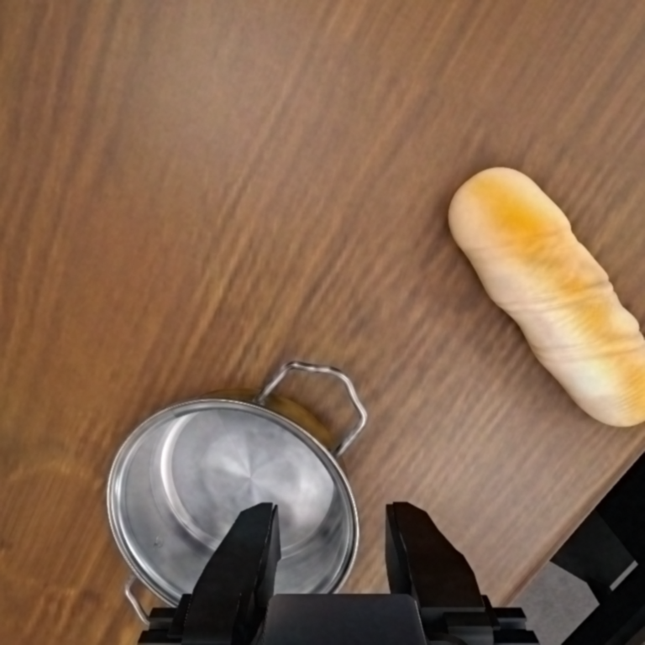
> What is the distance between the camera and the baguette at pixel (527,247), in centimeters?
Approx. 12.8 cm.
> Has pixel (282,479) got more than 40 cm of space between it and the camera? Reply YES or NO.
NO.
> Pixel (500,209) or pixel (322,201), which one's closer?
Pixel (500,209).
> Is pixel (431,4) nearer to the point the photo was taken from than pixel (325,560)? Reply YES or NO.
YES.
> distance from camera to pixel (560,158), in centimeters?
Approx. 14.5 cm.
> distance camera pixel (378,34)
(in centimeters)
Approx. 14.5 cm.
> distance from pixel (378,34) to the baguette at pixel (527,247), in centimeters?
Approx. 9.1 cm.
